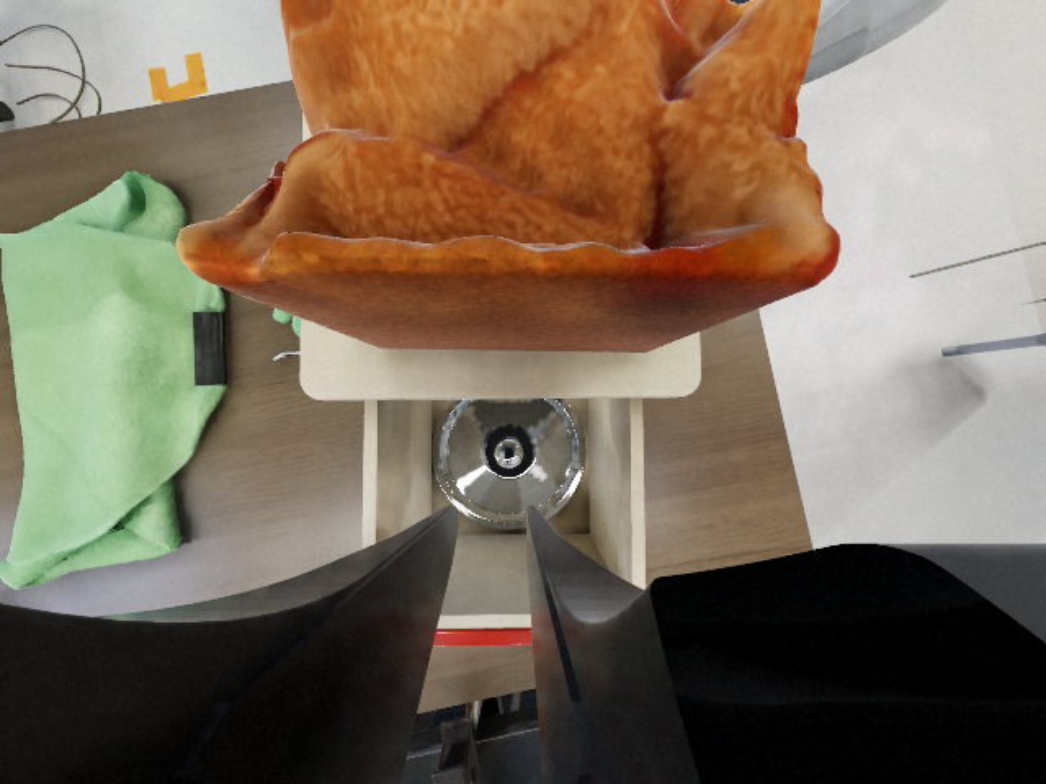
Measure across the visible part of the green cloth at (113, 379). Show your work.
True size ~ 24.6 cm
Edge pixels: (113, 182), (113, 564)
Apparent size = 564 - 182 = 382 px
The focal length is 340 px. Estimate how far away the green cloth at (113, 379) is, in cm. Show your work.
Depth = focal length * true size / apparent size = 340 * 24.6 / 382 = 21.9 cm
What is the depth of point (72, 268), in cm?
21.2
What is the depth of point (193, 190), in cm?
23.7
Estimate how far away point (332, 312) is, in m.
0.072
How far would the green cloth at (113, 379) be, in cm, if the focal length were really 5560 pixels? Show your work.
Depth = focal length * true size / apparent size = 5560 * 24.6 / 382 = 358.1 cm
